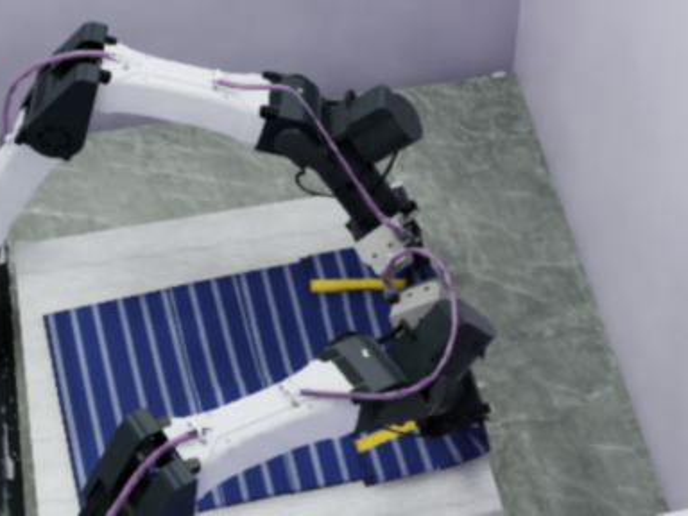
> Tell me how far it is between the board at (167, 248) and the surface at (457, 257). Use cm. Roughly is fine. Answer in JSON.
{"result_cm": 37}
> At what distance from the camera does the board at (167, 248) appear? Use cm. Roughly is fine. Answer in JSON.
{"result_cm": 189}
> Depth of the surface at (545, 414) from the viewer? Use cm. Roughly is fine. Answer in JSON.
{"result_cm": 185}
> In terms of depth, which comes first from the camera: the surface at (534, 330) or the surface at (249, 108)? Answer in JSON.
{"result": "surface at (249, 108)"}
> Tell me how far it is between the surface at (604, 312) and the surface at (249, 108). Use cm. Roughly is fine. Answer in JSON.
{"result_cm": 54}
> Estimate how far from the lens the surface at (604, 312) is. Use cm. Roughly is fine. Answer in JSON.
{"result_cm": 192}
